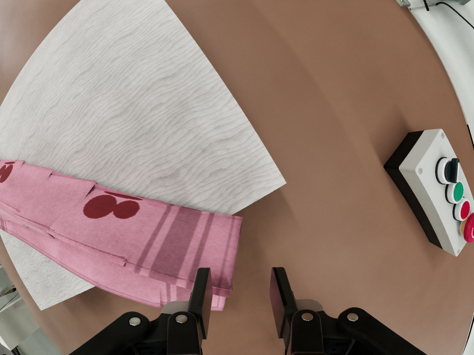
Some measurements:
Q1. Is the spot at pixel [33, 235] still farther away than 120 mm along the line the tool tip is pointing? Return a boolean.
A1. False

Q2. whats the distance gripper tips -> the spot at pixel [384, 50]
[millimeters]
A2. 334 mm.

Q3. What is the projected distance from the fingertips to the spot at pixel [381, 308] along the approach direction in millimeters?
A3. 108 mm.

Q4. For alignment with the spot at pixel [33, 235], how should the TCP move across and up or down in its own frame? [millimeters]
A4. Left: 302 mm; down: 39 mm.

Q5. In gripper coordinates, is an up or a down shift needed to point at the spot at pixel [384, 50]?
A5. Up.

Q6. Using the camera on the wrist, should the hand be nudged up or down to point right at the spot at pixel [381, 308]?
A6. Down.

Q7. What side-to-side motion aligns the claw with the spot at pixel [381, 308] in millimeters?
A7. Right: 238 mm.

